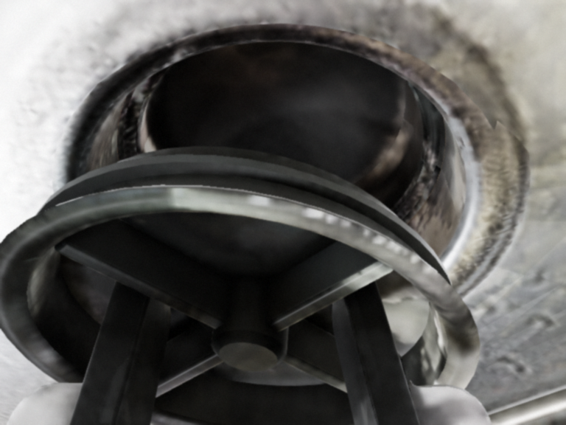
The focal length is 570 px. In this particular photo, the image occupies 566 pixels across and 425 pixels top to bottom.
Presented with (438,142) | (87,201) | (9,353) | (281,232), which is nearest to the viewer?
(87,201)

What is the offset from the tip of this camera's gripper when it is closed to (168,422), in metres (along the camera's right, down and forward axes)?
(-0.020, 0.033, 0.011)

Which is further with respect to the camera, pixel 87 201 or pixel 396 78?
pixel 396 78

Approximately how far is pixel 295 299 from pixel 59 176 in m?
0.060

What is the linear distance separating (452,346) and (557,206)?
0.136ft

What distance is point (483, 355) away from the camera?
0.541ft

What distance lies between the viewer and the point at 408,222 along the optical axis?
0.537 feet

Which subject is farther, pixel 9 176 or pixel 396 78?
pixel 396 78

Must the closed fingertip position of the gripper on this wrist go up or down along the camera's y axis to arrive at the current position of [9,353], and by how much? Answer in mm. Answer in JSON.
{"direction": "down", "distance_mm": 26}

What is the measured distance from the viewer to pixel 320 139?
18.1 centimetres

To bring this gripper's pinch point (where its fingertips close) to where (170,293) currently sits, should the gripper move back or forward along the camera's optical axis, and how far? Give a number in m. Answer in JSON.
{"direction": "back", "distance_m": 0.018}

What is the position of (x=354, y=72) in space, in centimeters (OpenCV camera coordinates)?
(2.0, -4.0, 16.3)

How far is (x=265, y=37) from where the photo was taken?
0.341ft

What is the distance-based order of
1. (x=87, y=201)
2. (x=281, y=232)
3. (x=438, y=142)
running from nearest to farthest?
(x=87, y=201)
(x=281, y=232)
(x=438, y=142)

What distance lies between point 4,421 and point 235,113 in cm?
13.5

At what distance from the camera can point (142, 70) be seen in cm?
10.9

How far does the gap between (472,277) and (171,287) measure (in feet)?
0.258

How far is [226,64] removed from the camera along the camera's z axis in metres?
0.162

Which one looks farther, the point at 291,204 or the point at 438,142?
the point at 438,142

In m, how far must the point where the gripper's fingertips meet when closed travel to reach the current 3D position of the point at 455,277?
0.055

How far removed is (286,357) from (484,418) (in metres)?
0.042

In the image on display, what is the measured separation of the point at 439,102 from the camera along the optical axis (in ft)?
0.367

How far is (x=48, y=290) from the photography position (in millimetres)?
114

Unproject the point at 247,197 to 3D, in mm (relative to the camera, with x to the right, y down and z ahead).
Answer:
(-5, -2, 86)

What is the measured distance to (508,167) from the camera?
0.397 feet

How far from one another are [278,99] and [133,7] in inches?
3.15

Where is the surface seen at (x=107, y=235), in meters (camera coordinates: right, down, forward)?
(-0.032, 0.004, 0.105)
